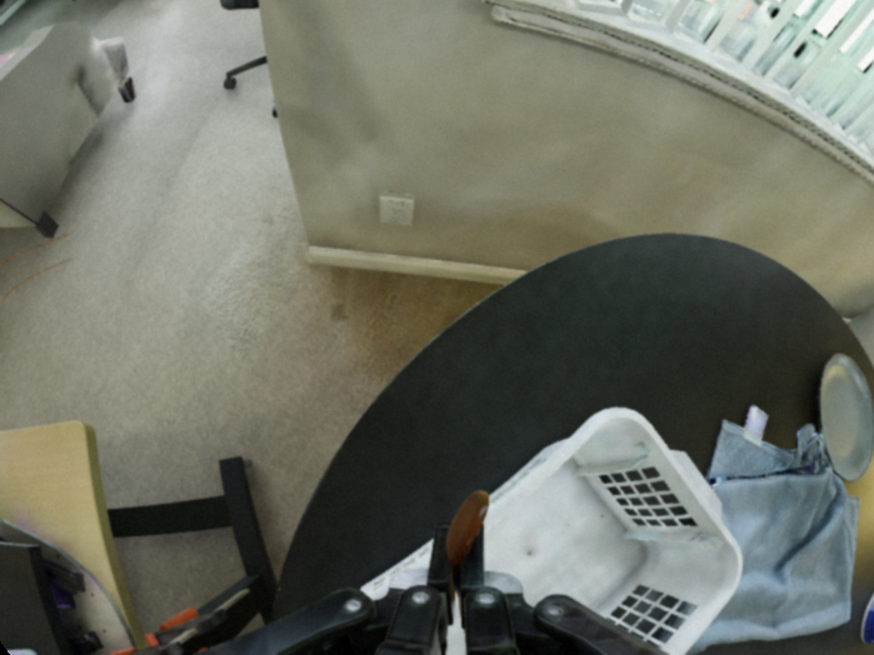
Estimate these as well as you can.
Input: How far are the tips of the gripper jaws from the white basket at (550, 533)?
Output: Around 21.8 cm.
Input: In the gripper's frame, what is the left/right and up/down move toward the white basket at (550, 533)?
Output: Right 6.9 cm, down 12.7 cm.
